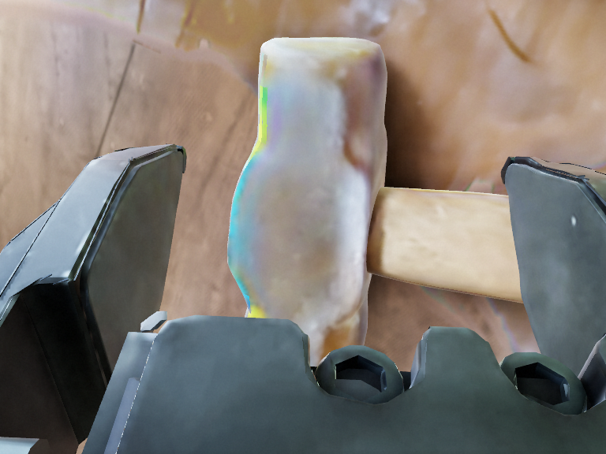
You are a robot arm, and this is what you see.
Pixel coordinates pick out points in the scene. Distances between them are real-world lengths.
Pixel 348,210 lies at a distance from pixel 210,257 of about 8.1cm.
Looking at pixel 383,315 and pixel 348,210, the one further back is pixel 383,315.
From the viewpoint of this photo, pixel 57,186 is 20.9cm away.
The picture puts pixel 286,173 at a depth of 14.0cm.
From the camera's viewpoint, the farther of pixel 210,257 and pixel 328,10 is pixel 210,257.
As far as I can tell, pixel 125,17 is 17.4cm from the camera.
